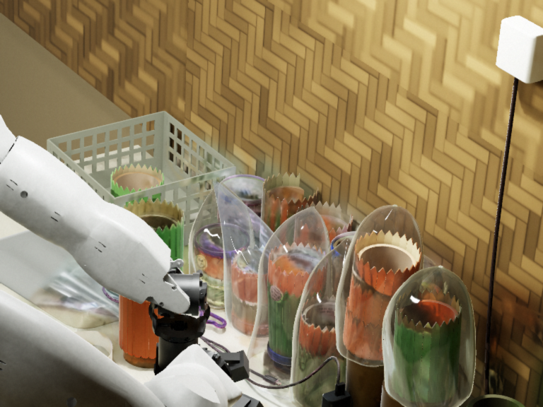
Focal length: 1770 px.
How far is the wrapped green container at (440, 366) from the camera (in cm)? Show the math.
True size ≈ 13.1 cm
Edge pixels: (381, 336), (475, 336)
Size in the image = 475 - 381 = 94 px
Depth = focal length · true size / size in the image = 1770 · 13.1 / 94 = 246.7 cm
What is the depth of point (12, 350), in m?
1.786
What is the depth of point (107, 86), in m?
3.499
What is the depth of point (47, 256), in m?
3.055
